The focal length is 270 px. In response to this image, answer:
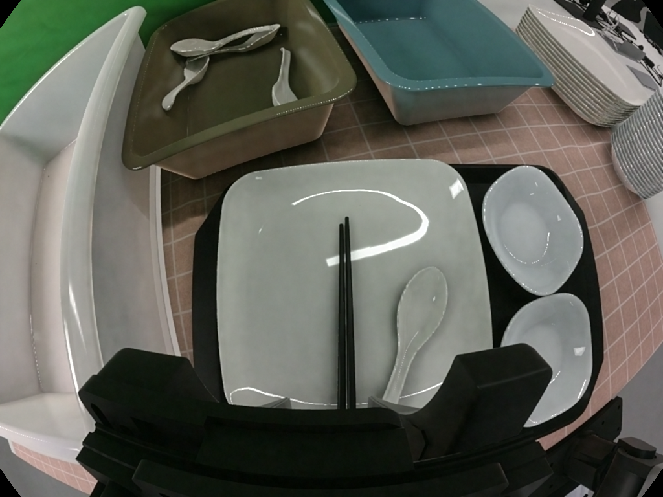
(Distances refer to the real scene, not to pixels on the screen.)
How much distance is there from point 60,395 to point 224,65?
21.36 inches

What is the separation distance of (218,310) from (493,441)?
223mm

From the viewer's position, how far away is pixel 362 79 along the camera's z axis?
312mm

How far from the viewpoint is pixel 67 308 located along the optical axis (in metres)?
0.101

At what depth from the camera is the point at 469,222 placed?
230mm

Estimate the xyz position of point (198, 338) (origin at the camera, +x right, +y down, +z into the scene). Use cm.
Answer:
(-12.1, 8.1, 21.9)

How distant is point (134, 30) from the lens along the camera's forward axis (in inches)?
7.28

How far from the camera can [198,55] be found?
31.4 centimetres

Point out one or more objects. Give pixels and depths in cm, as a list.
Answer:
- blue bin [432, 60]: 31.4 cm
- black chopstick [348, 270]: 23.0 cm
- white dish [538, 233]: 24.1 cm
- white spoon [416, 329]: 22.1 cm

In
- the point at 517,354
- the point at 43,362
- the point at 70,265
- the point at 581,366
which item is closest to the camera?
the point at 517,354

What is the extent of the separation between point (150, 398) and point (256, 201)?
23.3 centimetres

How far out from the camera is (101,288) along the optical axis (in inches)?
5.87

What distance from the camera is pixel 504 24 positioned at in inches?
8.91

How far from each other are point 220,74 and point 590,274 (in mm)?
551

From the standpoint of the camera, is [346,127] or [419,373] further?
[346,127]

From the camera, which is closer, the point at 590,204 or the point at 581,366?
the point at 581,366

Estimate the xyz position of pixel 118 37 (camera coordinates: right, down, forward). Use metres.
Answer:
(-0.232, -0.231, 0.169)

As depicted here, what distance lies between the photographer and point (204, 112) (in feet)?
1.006
